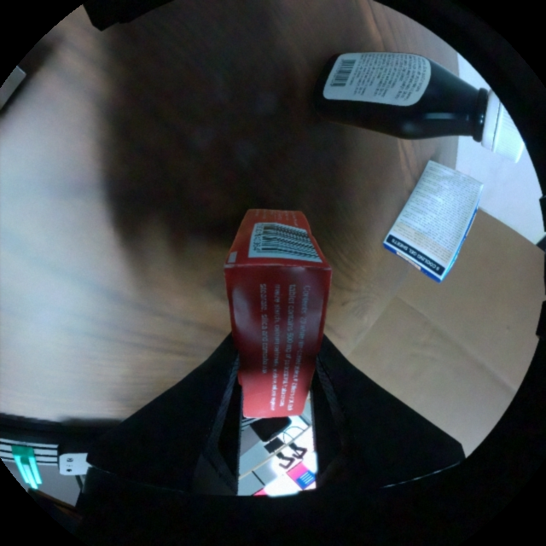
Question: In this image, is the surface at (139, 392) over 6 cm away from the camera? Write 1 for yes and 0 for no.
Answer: 1

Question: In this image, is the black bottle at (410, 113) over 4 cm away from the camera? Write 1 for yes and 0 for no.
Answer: 1

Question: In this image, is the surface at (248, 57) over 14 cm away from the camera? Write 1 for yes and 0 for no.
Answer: 0

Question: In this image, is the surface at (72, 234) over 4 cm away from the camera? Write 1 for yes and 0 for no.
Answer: 1

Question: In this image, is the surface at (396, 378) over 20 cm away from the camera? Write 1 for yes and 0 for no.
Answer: 1

